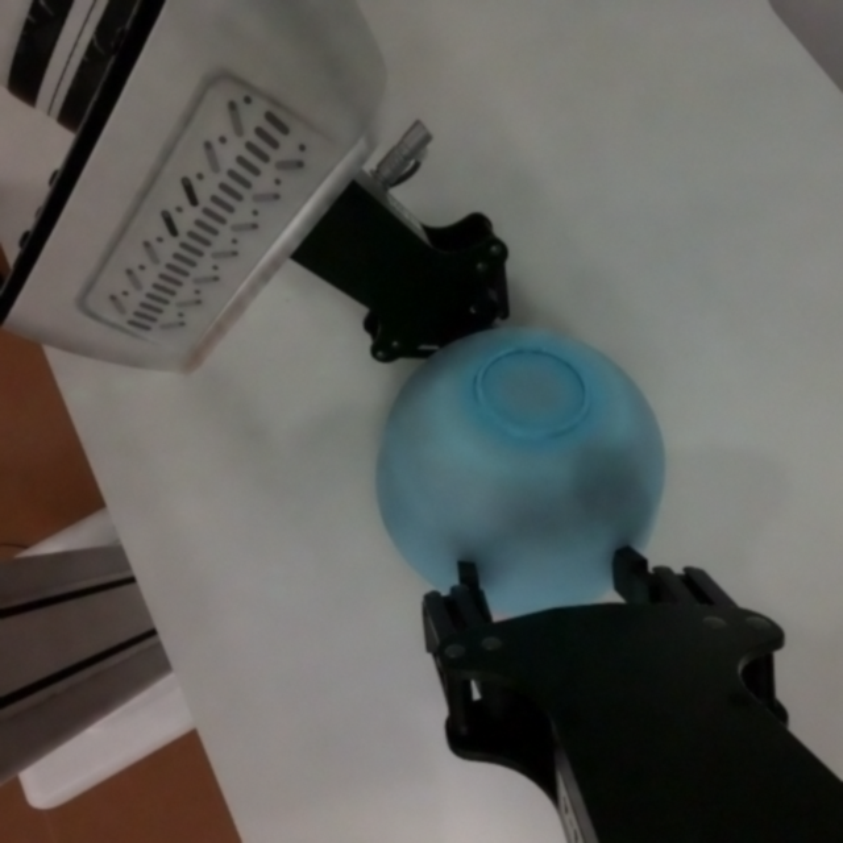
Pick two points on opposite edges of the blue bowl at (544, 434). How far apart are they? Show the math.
Physical span ~ 12.5 cm
Opposite edges: (387, 417), (655, 524)
Apparent span = sqrt((655 - 387)**2 + (524 - 417)**2) = 289 px
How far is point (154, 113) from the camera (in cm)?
7.3
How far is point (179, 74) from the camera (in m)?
0.070
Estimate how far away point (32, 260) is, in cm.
8.5
